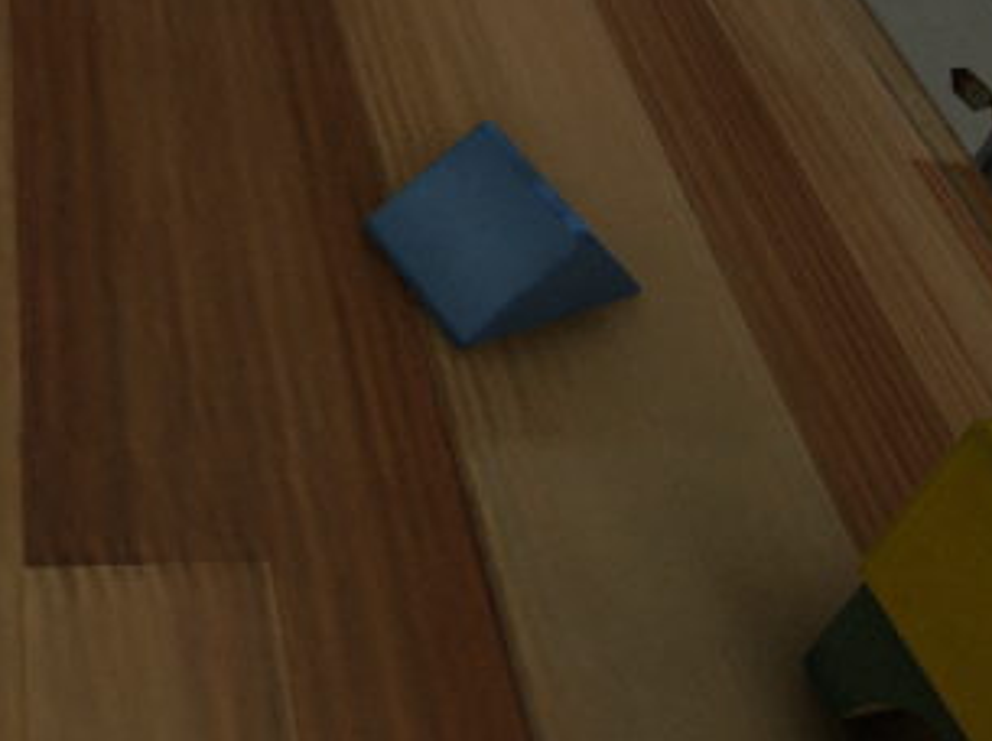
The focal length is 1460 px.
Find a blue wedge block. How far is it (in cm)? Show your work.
Position in the image: (456, 225)
Opposite edges: (424, 169), (552, 321)
Size in the image = sqrt((552 - 424)^2 + (321 - 169)^2) = 199 px
Physical size ≈ 3.2 cm
Distance from the camera = focal length * physical size / size in the image = 1460 * 3.2 / 199 = 23.5 cm
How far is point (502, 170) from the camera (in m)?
0.231
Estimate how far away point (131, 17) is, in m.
0.258
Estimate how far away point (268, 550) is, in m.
0.186
